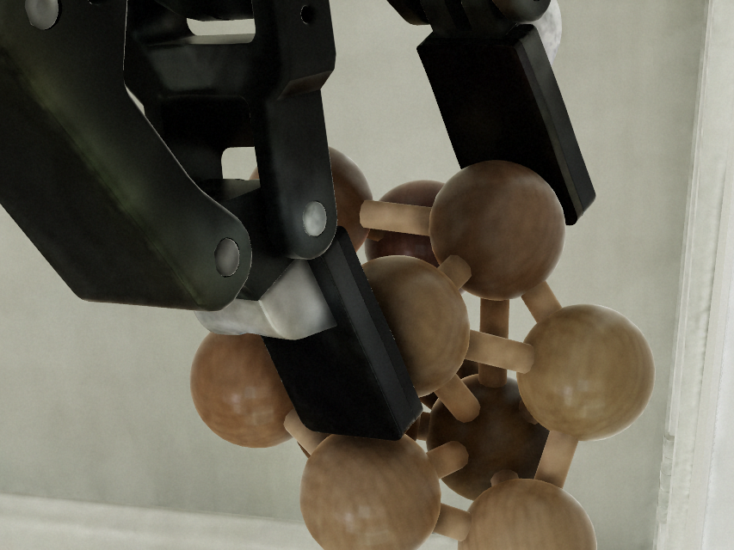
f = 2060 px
Operator: depth of point column 650, row 66
(in millimeters) Use a full sentence.
Robot: From the lens, point column 650, row 66 is about 1102 mm away.
Operator: How far apart are point column 519, row 381 and point column 652, row 323 in real space, point to point, in millimeters? Use a full sentence.
Robot: The straight-line distance between point column 519, row 381 and point column 652, row 323 is 888 mm.
Operator: Looking at this photo, what's the depth of point column 663, row 203, in millimeters? Tell me briefly.
Robot: The depth at point column 663, row 203 is 1166 mm.
